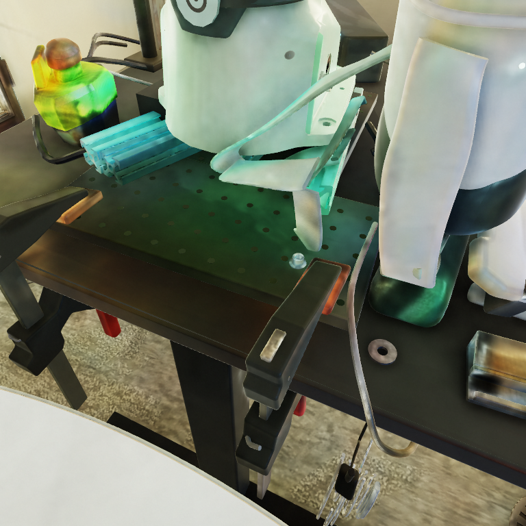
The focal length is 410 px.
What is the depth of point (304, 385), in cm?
26.3
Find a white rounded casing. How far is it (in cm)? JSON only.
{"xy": [474, 117], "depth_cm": 16.2}
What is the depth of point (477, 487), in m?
0.900
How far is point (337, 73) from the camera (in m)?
0.256
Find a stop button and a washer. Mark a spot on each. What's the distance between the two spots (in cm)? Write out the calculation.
Stop button: pixel (64, 78), depth ≈ 42.2 cm
Washer: pixel (385, 361), depth ≈ 26.8 cm
Offset in the image plane ≈ 38.1 cm
Depth offset = 42.2 - 26.8 = 15.4 cm
Straight-line distance = √(offset in the image plane² + depth offset²) = √(38.1² + 15.4²) = 41.1 cm
